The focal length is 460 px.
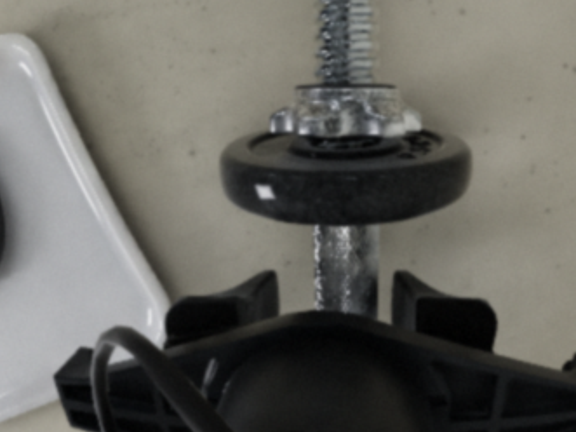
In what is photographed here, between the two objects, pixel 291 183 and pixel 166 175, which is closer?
pixel 291 183

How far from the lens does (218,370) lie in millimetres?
114

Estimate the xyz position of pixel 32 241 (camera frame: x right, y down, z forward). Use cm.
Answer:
(-15.0, 1.4, 24.3)

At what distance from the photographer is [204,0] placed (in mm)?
204

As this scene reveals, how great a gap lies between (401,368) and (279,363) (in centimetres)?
3.0

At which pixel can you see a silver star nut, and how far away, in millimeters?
[303, 114], 145 millimeters

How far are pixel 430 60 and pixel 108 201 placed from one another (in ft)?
0.56

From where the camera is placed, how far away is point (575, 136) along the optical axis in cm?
19.8

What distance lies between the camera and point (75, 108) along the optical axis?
225 mm

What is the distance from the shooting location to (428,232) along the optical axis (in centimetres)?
22.0

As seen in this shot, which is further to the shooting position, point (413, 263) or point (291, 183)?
point (413, 263)

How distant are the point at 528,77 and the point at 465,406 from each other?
16.0cm

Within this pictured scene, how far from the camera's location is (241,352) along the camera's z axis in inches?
4.40

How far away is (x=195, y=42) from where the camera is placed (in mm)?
210

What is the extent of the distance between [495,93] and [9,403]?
1.189 feet

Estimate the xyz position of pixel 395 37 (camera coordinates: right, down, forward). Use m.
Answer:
(0.048, -0.083, 0.198)

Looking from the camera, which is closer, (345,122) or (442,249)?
(345,122)

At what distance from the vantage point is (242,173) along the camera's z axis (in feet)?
0.46
